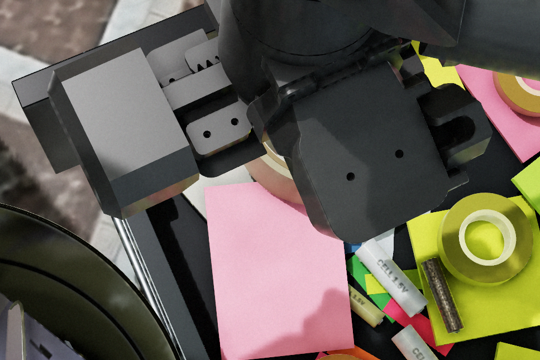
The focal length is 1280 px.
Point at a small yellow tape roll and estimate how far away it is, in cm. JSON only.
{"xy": [452, 257], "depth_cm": 72.8}
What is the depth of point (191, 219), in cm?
75.5
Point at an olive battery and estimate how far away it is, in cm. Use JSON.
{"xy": [371, 316], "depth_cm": 73.2}
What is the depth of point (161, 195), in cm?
49.4
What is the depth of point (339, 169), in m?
0.461
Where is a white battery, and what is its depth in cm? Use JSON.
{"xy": [381, 272], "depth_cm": 73.2}
